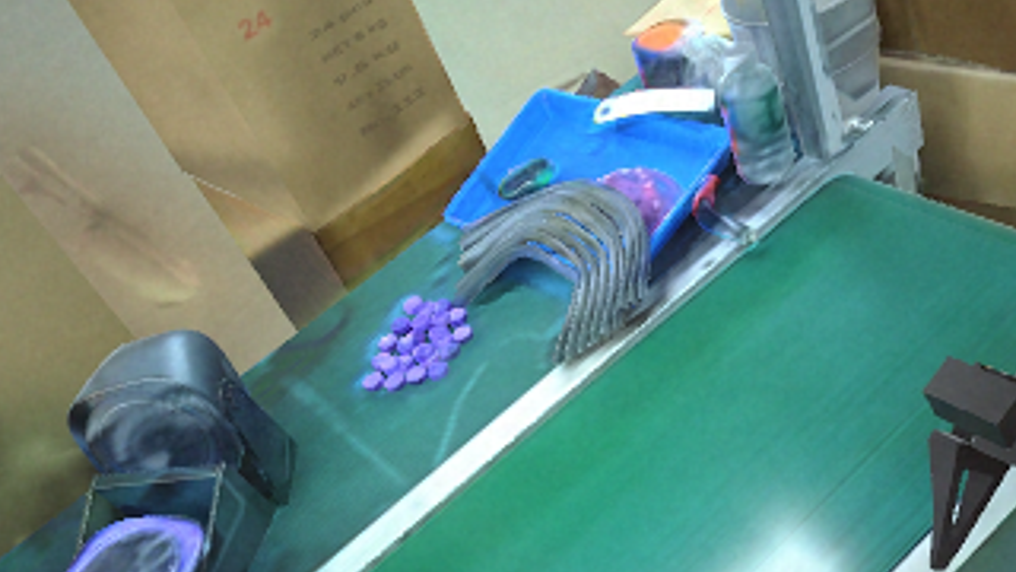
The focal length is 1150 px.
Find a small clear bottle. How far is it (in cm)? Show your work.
Position in the image: (747, 115)
Edges: (737, 41), (770, 183)
Size in pixels = sqrt((770 - 737)**2 + (183 - 41)**2) = 146 px
True size ~ 15.9 cm
Depth = focal length * true size / size in pixels = 1150 * 15.9 / 146 = 125.2 cm
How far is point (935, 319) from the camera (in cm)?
111.0
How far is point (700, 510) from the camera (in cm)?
103.8
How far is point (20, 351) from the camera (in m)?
2.115
